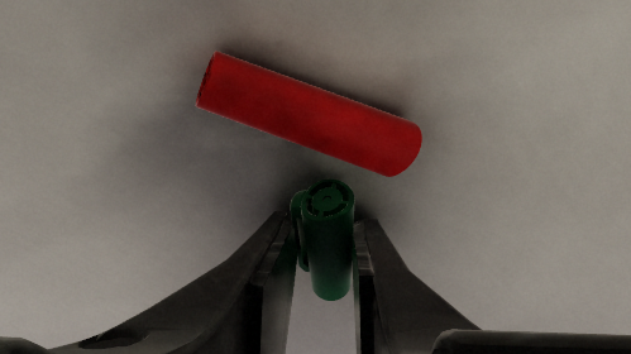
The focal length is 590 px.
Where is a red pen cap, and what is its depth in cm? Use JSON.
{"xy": [224, 86], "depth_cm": 10.1}
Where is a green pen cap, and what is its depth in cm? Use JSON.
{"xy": [320, 219], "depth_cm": 12.7}
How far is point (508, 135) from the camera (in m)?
0.12
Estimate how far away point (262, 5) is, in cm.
10.0
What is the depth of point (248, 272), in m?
0.10
